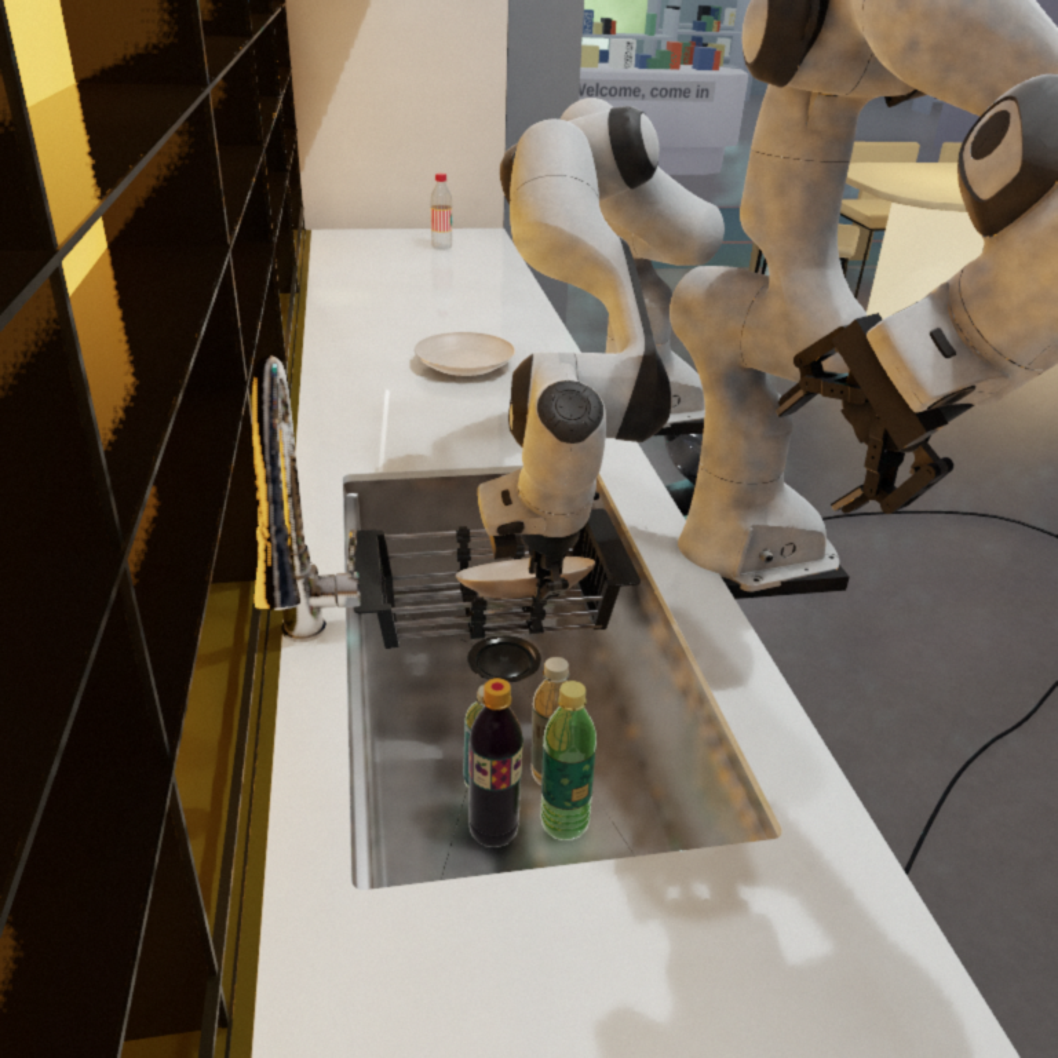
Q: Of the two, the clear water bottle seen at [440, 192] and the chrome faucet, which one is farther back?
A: Probably the clear water bottle.
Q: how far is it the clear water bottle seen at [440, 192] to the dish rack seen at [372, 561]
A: The distance is about 5 feet.
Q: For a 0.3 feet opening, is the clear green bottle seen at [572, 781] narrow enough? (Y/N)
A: Y.
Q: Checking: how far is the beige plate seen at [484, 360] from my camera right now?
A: Looks like 6 feet.
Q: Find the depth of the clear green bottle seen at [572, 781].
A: Approximately 4 feet.
